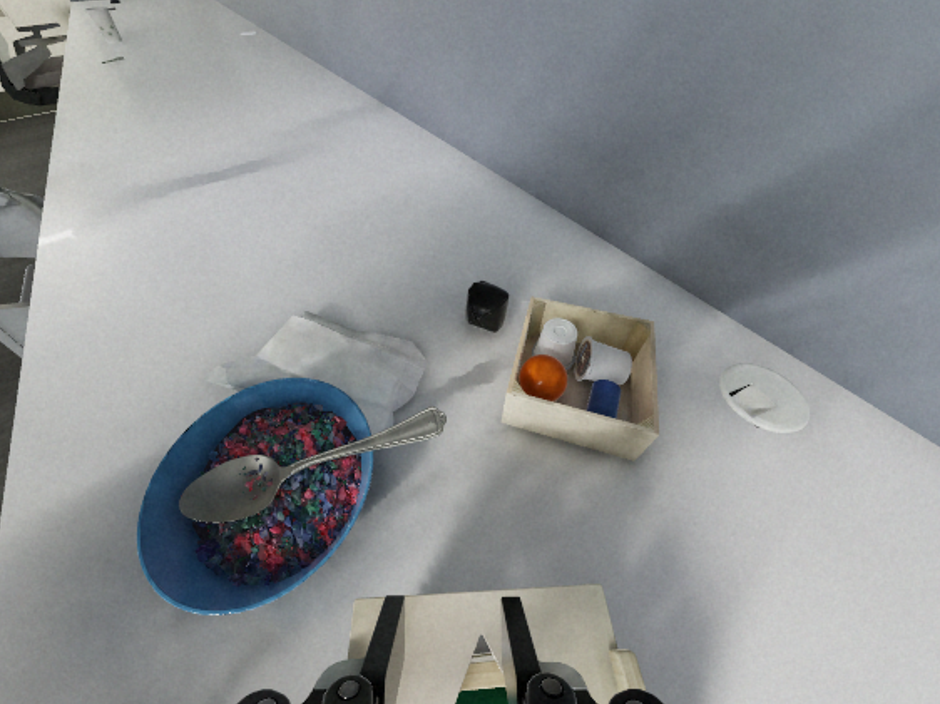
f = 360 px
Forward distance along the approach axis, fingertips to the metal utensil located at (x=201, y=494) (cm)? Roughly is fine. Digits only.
16

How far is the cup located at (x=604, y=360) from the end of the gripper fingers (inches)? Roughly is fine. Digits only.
12

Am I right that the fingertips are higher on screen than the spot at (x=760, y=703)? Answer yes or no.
Yes.

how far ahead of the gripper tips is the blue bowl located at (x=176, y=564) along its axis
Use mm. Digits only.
144

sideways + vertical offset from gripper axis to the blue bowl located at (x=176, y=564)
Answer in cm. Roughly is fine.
left by 20, down by 5

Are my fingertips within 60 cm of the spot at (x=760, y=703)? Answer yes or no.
Yes.

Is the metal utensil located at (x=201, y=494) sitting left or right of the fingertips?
left

